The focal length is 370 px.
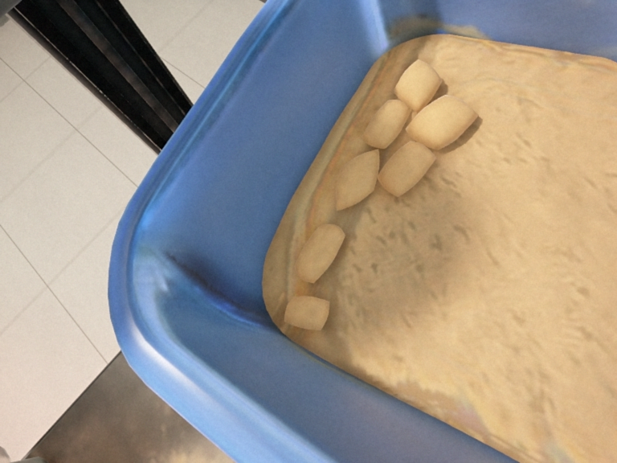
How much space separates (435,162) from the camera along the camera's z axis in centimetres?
21.6

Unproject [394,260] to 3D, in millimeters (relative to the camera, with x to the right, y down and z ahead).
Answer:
(48, 16, 207)

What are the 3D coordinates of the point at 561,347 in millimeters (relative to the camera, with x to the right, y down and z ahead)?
(124, 57, 179)

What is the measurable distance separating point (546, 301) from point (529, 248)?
1.08 inches

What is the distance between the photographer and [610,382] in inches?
6.73

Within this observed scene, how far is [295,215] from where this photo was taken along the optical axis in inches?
8.71

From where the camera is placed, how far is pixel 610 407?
0.554 feet

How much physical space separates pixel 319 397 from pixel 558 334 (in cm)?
12.4

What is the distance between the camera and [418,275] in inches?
8.07

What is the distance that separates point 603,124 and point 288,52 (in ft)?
0.576

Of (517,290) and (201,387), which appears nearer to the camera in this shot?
(201,387)

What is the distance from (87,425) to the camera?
0.231 metres

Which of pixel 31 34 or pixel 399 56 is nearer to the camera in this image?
pixel 399 56

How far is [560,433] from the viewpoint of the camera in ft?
0.565

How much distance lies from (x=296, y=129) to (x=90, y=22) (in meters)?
0.360

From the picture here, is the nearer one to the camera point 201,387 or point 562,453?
point 201,387

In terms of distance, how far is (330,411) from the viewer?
0.464 feet
